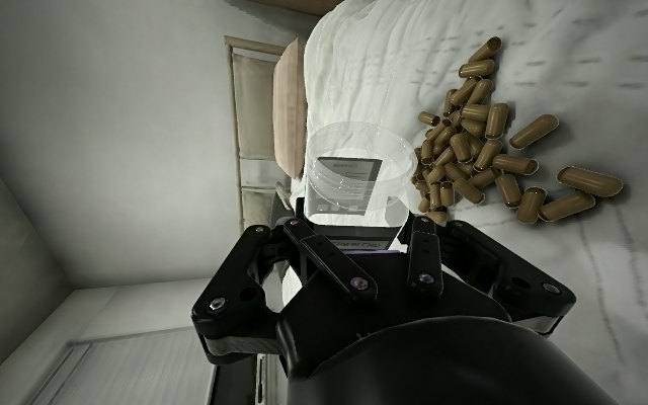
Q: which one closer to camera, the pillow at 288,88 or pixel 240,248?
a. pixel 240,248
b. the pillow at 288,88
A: a. pixel 240,248
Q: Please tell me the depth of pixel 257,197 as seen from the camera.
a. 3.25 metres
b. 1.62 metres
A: b. 1.62 metres
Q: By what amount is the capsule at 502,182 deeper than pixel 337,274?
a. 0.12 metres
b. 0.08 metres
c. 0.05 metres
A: b. 0.08 metres
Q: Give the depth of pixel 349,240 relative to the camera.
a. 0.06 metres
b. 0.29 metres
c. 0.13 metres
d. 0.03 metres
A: c. 0.13 metres
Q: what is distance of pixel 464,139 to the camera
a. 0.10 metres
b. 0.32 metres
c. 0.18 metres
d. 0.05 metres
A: c. 0.18 metres
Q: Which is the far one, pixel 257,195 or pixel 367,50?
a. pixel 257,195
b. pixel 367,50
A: a. pixel 257,195
